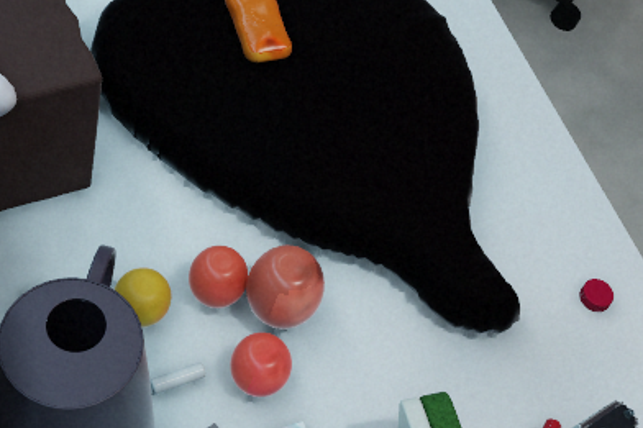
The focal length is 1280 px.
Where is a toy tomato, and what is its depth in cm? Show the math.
Location: (284, 273)
Opposite edges: (256, 316), (314, 258)
Apparent size = sqrt((314 - 256)^2 + (316 - 258)^2) = 82 px
Real size ≈ 7.3 cm
Distance from the camera = focal length * real size / apparent size = 1280 * 7.3 / 82 = 114.0 cm
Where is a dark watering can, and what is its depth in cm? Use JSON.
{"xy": [43, 389], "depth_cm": 91.1}
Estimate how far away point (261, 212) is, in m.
1.211
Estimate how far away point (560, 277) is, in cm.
126.2
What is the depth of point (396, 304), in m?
1.207
